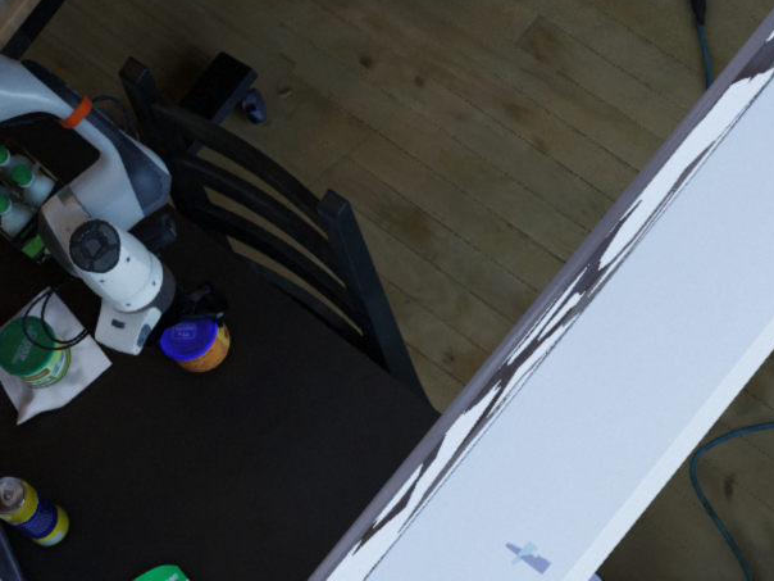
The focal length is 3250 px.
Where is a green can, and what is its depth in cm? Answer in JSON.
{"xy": [57, 375], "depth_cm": 453.4}
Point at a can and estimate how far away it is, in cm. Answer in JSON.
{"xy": [199, 366], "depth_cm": 446.2}
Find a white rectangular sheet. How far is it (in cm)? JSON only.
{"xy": [86, 364], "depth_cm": 454.3}
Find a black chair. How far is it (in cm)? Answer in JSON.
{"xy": [144, 98], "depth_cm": 437.9}
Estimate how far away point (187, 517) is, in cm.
441.0
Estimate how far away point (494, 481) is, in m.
2.892
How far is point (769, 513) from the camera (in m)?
4.965
